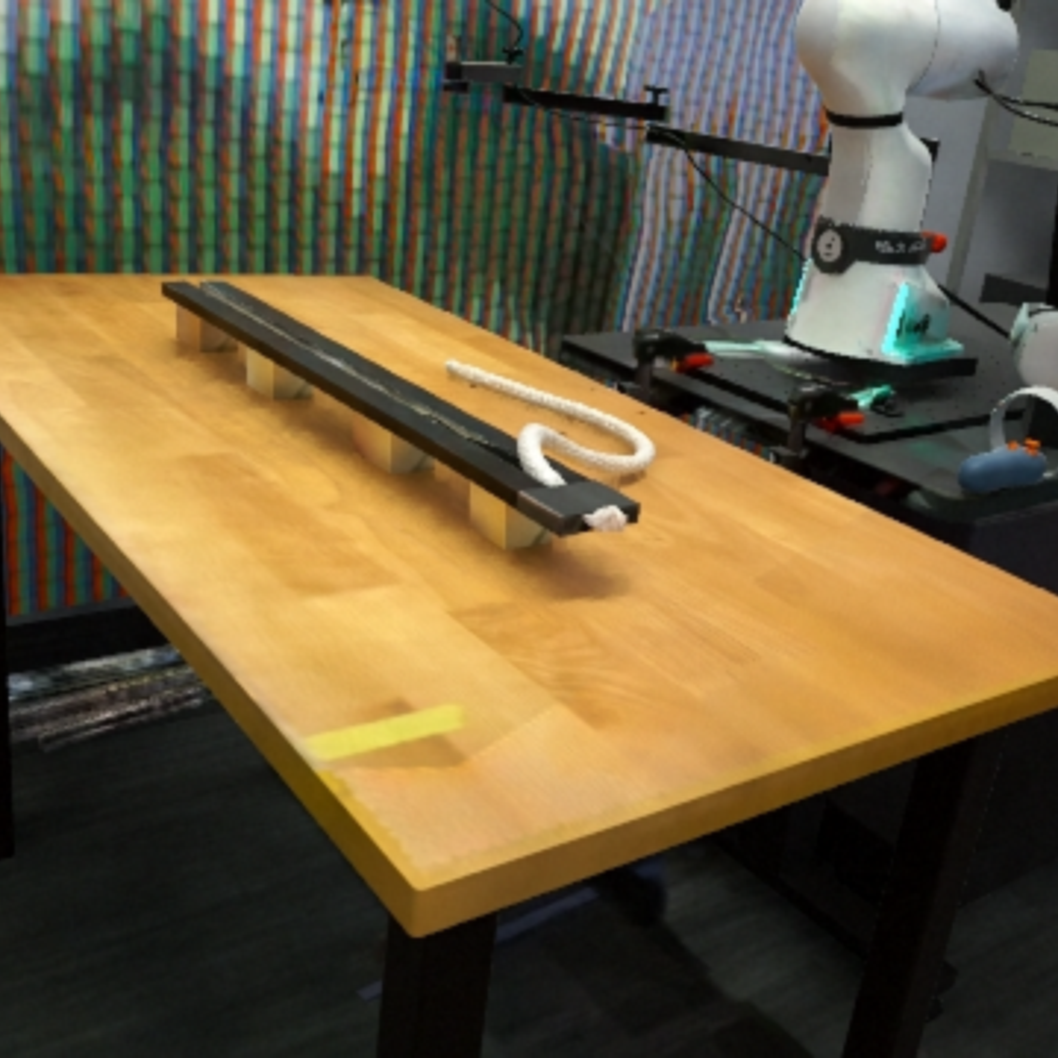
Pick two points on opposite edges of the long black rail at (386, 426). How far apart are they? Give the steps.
Real span ≈ 7.7 cm
Endpoints: (368, 461), (410, 382)
Span in the image = √((410 − 368)² + (461 − 382)²) = 89 px
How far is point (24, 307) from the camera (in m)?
1.35
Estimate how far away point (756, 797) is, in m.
0.67
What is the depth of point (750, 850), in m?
1.74
